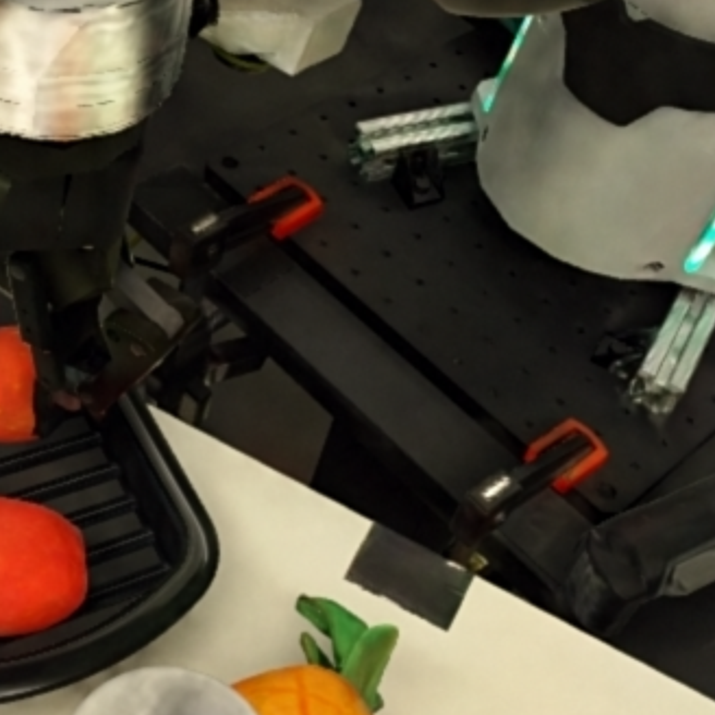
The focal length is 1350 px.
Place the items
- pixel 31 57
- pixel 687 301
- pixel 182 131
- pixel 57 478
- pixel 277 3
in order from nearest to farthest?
pixel 31 57 → pixel 277 3 → pixel 57 478 → pixel 687 301 → pixel 182 131

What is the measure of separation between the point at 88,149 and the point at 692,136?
0.37 meters

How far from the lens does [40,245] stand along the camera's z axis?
420 millimetres

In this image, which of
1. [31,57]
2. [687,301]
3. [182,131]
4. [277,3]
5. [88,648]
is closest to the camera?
[31,57]

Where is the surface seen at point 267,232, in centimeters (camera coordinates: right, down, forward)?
(-4.9, -6.7, 72.4)

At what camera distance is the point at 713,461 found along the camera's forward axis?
71.7cm

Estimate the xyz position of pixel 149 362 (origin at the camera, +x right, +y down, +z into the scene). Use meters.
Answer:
(-0.070, 0.002, 0.450)

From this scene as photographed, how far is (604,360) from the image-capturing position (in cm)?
72.1

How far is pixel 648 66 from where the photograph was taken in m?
0.64

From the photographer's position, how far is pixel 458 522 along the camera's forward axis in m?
0.62

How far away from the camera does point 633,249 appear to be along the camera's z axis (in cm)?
71.4

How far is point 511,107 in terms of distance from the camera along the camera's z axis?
0.73m

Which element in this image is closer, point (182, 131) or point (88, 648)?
point (88, 648)

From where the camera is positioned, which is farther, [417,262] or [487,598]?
[417,262]

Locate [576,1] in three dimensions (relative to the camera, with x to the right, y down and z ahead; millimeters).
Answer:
(56, -91, 349)

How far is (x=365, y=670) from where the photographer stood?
0.47 meters

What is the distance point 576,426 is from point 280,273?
0.590 ft

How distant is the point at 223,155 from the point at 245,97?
0.244 feet

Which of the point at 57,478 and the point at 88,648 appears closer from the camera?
the point at 88,648

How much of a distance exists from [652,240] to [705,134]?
2.60 inches

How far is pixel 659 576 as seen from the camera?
615 mm

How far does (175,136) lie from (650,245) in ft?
0.91
